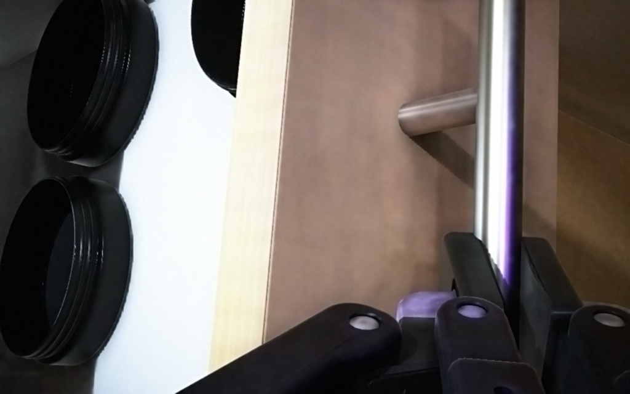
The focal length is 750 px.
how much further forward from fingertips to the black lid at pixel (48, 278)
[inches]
8.4 in
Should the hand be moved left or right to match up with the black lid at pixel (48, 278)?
left
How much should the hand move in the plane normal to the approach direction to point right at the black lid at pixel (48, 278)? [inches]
7.9 in to the left and 4.2 in down
